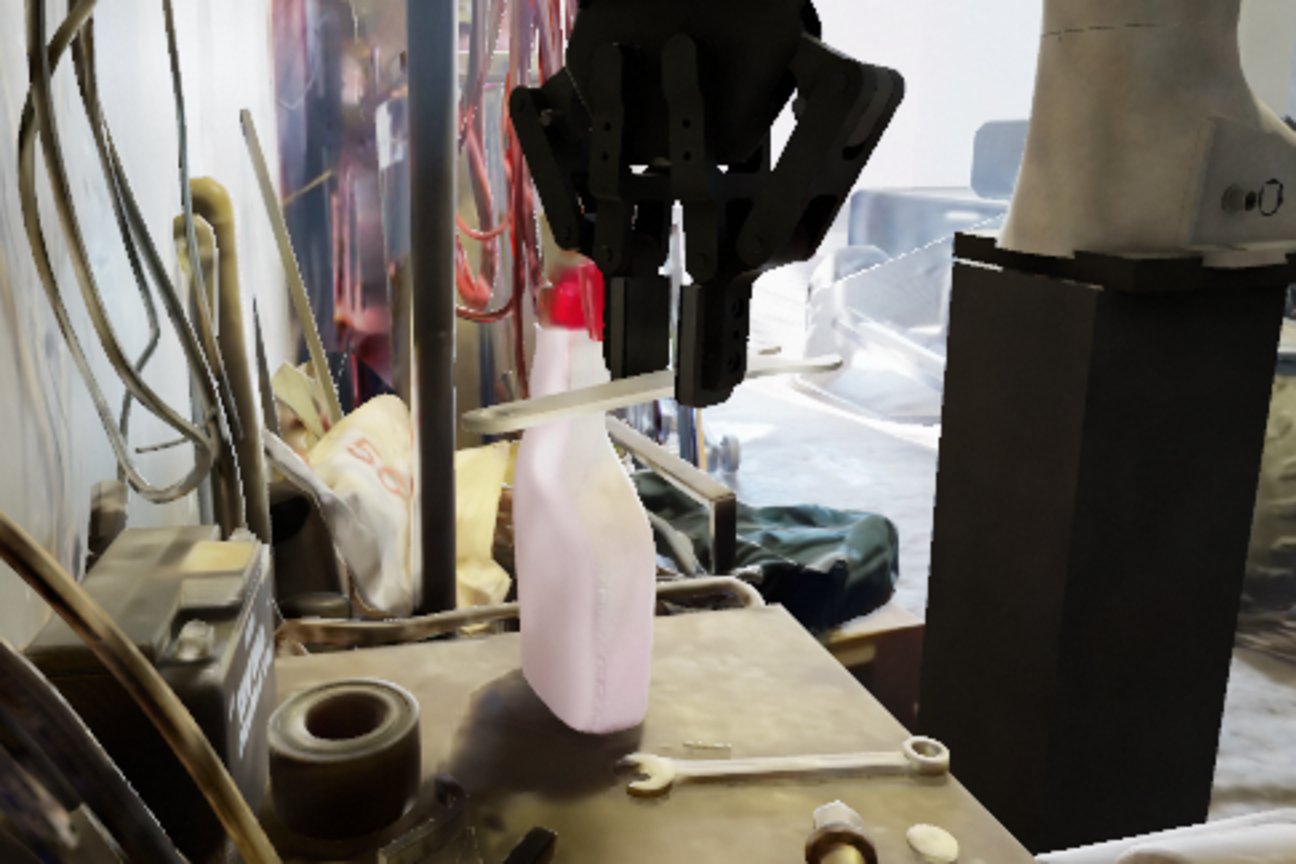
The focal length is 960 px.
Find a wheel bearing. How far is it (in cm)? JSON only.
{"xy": [348, 785], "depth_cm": 38.2}
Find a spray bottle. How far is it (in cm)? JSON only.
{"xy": [574, 486], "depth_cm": 45.6}
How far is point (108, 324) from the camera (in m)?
0.45
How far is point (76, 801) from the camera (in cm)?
22.2
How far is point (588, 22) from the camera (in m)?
0.30
